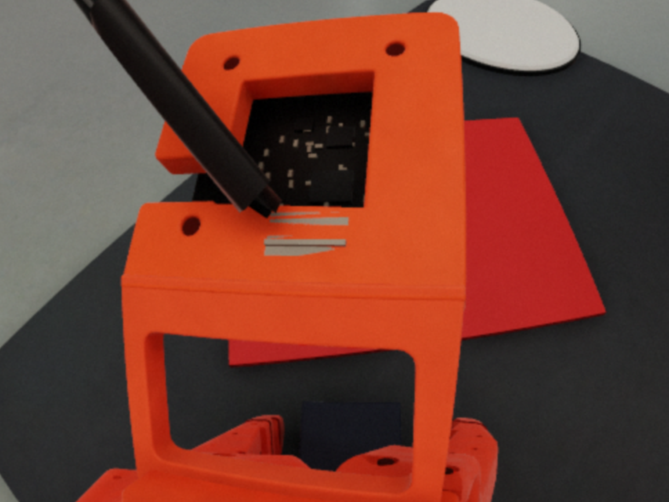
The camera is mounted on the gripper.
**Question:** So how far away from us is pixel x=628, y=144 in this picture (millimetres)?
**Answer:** 250

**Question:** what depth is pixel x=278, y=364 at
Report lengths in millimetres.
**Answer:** 190

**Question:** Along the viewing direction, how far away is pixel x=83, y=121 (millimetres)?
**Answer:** 284

